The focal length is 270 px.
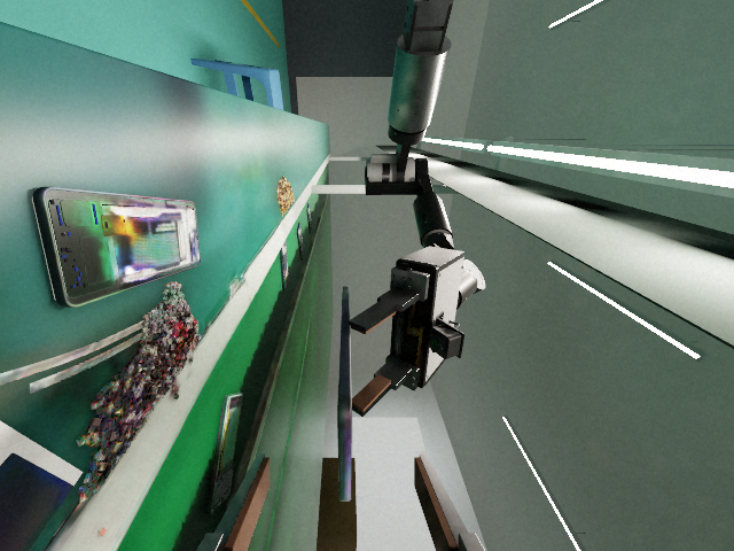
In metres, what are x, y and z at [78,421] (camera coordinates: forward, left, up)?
(0.172, 0.210, -0.104)

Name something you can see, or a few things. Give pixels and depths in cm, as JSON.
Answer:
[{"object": "smartphone", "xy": [342, 432], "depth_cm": 14.2}, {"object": "phone", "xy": [226, 470], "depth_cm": 44.8}]

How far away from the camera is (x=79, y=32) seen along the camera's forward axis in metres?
0.814

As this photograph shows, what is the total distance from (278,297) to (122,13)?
4.590 feet

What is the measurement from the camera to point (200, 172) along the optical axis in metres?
0.324

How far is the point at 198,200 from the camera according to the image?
0.322 metres

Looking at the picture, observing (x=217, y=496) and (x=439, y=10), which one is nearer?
(x=439, y=10)

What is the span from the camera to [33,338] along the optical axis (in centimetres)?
14.3

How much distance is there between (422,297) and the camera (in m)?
0.259

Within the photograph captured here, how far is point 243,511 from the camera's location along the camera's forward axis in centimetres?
10.3

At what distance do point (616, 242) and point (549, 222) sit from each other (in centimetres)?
13.6

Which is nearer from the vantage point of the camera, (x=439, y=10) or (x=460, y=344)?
(x=460, y=344)

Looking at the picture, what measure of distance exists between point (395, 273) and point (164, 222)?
239mm

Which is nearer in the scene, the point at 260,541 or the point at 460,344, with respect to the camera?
the point at 460,344

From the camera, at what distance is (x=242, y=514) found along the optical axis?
3.99 inches

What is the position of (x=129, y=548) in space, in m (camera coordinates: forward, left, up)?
(0.247, 0.242, -0.271)

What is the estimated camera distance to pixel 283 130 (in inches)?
30.88

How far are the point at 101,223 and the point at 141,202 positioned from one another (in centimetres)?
4.8
